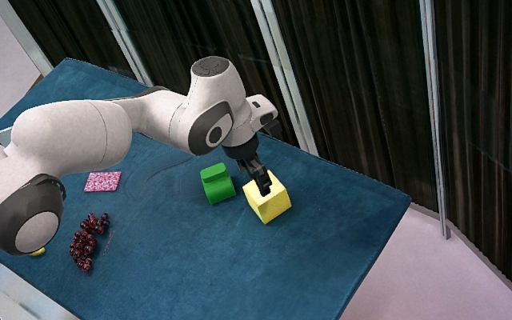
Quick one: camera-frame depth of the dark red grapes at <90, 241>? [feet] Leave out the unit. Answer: 5.3
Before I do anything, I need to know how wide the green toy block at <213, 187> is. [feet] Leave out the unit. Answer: 0.2
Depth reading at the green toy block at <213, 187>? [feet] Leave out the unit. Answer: 5.3
